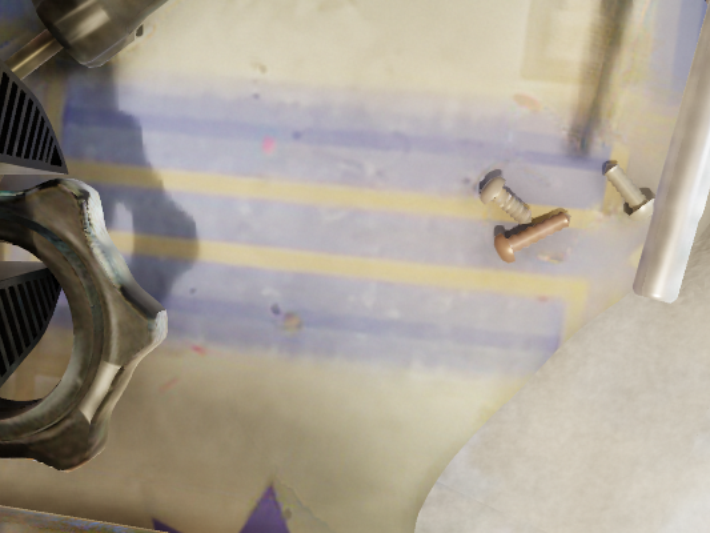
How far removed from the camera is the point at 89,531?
0.21 m

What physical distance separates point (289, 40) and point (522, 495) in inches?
5.20

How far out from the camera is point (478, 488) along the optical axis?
0.667 ft

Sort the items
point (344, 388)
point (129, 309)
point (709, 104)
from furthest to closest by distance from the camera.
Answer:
point (344, 388), point (129, 309), point (709, 104)

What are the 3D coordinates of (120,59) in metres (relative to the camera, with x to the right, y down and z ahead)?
(-0.064, -0.056, 0.215)

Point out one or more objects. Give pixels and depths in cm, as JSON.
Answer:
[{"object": "black plastic lock nut", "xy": [23, 427], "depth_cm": 17.1}]

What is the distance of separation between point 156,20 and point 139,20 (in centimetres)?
1.3

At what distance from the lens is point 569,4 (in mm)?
202

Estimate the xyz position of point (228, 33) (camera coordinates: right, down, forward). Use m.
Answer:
(-0.034, -0.062, 0.211)

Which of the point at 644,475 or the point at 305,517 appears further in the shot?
the point at 305,517

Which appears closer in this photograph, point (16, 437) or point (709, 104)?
point (709, 104)

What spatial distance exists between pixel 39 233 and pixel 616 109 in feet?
0.47

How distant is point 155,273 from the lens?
0.22 meters

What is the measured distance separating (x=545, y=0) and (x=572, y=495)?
4.90 inches

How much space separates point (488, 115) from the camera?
0.675ft

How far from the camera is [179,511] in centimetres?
22.0

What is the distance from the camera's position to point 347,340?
0.697ft

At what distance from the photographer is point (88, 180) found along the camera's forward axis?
0.22 meters
